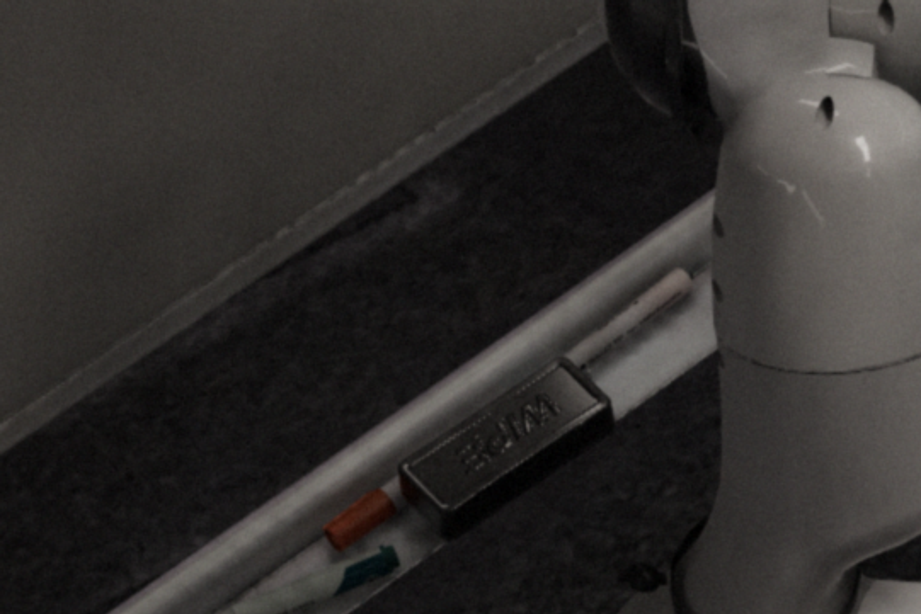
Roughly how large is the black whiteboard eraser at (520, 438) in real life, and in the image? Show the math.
Real size ≈ 12.9 cm
Edges: (415, 509), (597, 387)
Apparent size = √((597 − 415)² + (509 − 387)²) = 219 px
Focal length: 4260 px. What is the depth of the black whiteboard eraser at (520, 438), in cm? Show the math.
Depth = focal length × real size / apparent size = 4260 × 12.9 / 219 = 250.9 cm
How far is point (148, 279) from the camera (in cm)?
231.6
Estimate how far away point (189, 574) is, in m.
2.476
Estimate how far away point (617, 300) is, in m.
2.588
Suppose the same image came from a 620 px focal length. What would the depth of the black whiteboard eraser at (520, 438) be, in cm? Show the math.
Depth = focal length × real size / apparent size = 620 × 12.9 / 219 = 36.5 cm
